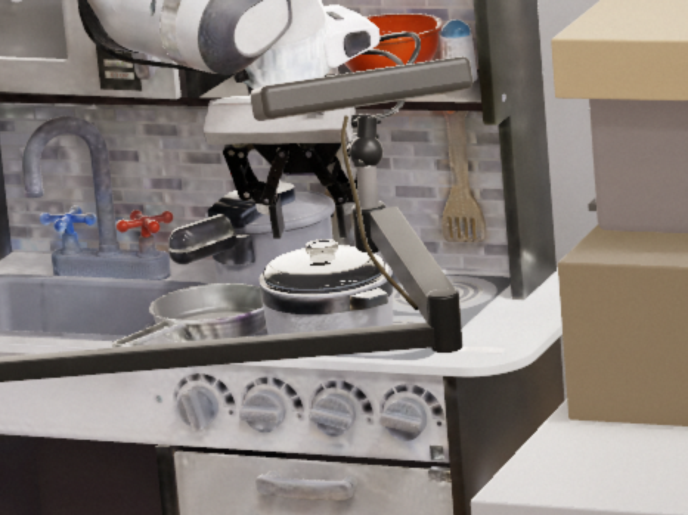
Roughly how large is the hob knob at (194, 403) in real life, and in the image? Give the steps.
True size ~ 4.1 cm
Edge pixels: (183, 392), (212, 421)
Apparent size = sqrt((212 - 183)**2 + (421 - 392)**2) = 41 px
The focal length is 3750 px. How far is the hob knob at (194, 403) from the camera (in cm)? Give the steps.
Distance = focal length * true size / apparent size = 3750 * 4.1 / 41 = 375.0 cm
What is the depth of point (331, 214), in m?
3.72
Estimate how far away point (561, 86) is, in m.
2.63
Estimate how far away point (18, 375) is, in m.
2.80
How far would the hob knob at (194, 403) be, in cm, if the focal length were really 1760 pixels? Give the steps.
Distance = focal length * true size / apparent size = 1760 * 4.1 / 41 = 176.0 cm
